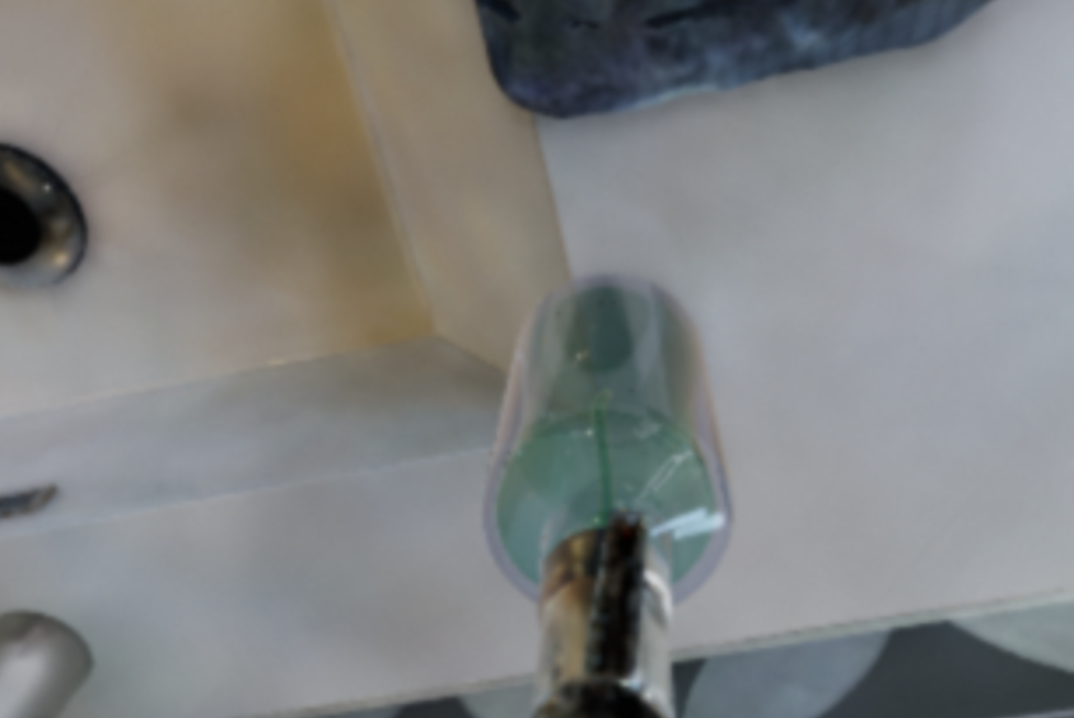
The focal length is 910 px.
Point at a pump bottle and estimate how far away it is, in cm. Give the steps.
Pixel: (568, 464)
Edges: (497, 435), (720, 441)
Apparent size = √((720 - 497)² + (441 - 435)²) = 223 px
Real size ≈ 6.1 cm
Distance = focal length · real size / apparent size = 910 · 6.1 / 223 = 24.9 cm
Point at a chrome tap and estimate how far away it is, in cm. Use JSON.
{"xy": [1, 709], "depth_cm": 36.1}
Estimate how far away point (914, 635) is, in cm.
39.6
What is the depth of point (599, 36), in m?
0.27
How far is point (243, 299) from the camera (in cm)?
46.7
